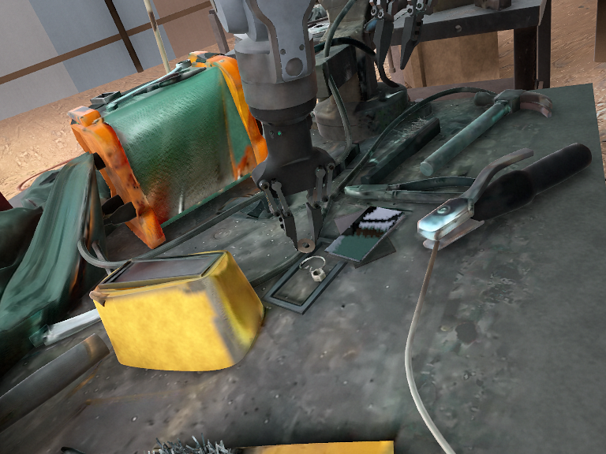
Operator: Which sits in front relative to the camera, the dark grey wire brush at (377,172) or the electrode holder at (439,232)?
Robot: The electrode holder.
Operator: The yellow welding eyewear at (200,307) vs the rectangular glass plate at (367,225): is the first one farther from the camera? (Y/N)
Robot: N.
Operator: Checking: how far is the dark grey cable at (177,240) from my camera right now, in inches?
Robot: Approximately 24.3 inches.
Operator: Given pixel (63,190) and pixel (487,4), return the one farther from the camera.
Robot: Pixel (487,4).
